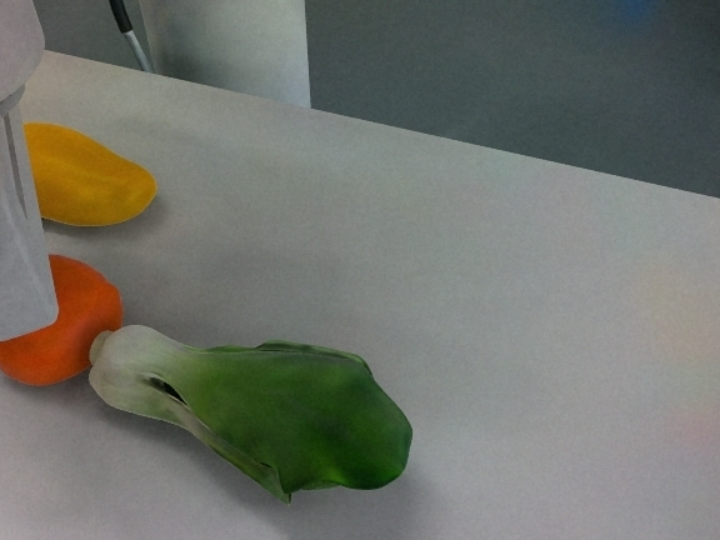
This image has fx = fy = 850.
Operator: how far is pixel (718, 68) from pixel (384, 118) in real life
In centimetres, please. Answer in JSON.
Robot: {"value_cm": 74.3}
Operator: how far is pixel (650, 388) from pixel (578, 279) in real life
In centimetres, please. Answer in JSON.
Robot: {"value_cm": 8.1}
Operator: how far is pixel (569, 346) from pixel (125, 88) in real life
In centimetres, please. Answer in JSON.
Robot: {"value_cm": 38.4}
Operator: Which of the two, pixel (384, 118) or pixel (295, 469), is further from the camera? Answer in JSON.
Robot: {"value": "pixel (384, 118)"}
